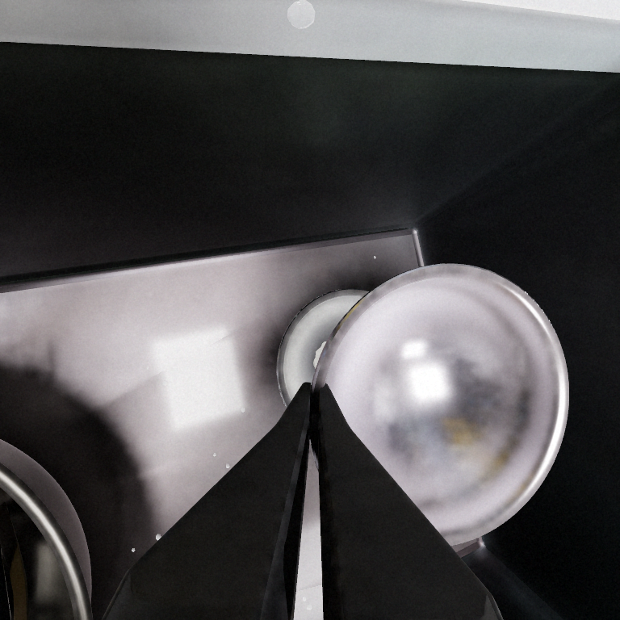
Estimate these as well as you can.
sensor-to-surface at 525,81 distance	106mm
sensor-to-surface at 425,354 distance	153mm
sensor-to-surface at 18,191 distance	107mm
